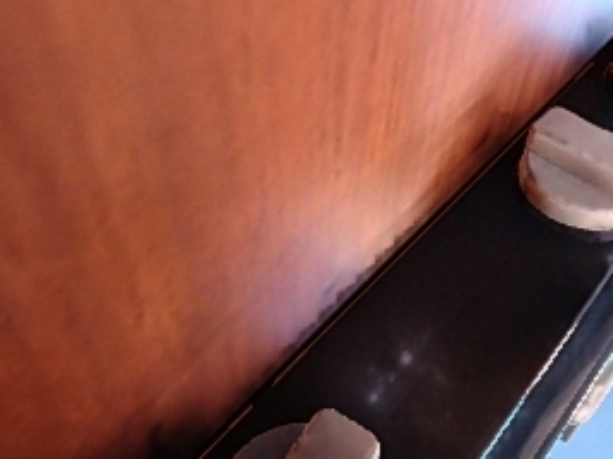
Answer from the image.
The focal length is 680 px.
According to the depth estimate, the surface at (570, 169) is 13.7 cm from the camera.
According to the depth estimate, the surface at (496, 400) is 11.4 cm from the camera.
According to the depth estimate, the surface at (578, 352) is 12.7 cm from the camera.
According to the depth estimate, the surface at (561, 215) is 13.5 cm from the camera.
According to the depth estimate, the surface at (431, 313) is 12.5 cm from the camera.
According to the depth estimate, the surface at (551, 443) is 12.0 cm from the camera.
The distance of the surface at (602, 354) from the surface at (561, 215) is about 2.8 cm.
